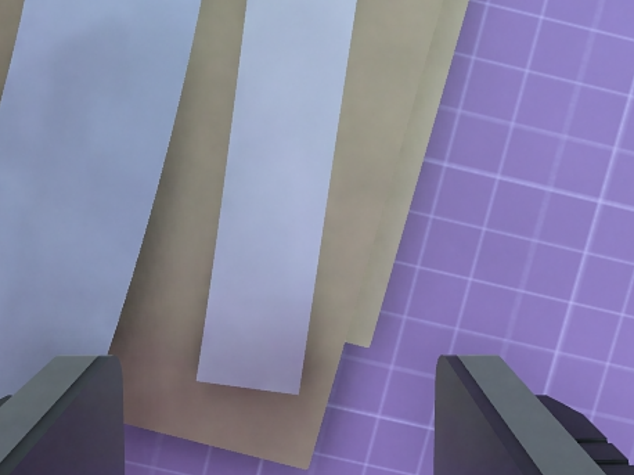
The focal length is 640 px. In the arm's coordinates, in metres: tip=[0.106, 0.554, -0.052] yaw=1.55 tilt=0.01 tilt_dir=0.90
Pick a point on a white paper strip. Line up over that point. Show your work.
White paper strip: pixel (281, 201)
Where the gripper would land: (283, 337)
Offset right in the picture ≈ -0.001 m
Offset up in the picture ≈ 0.025 m
Picture right, in the arm's axes = (cos(yaw), sin(yaw)) = (cos(1.55), sin(1.55)) = (0.021, 1.000)
Picture up, in the arm's axes = (-sin(yaw), cos(yaw)) = (-1.000, 0.021)
Move = offset right · picture right + offset up · picture up = -0.001 · (0.021, 1.000) + 0.025 · (-1.000, 0.021) = (-0.025, 0.000) m
New position = tip + move = (0.106, 0.554) + (-0.025, 0.000) = (0.081, 0.554) m
Distance to move = √((-0.025)² + 0.000²) = 0.025 m
Lined up before the move (within 0.02 m)? 0.025 ≥ 0.02, so no
